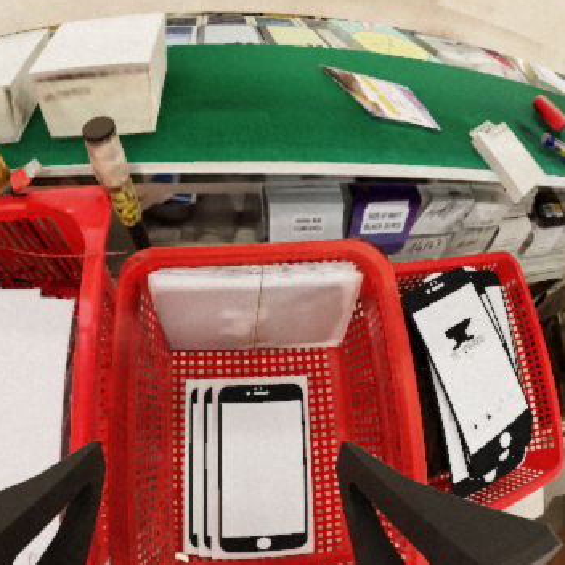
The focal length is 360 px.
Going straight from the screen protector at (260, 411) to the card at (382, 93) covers 303 mm.
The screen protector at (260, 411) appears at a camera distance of 289 mm.
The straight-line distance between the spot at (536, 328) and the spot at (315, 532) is 269 mm.
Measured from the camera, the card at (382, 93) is 295 mm away.
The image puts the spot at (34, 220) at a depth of 219 mm.
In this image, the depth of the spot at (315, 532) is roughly 267 mm.
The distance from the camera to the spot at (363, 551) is 87 mm.
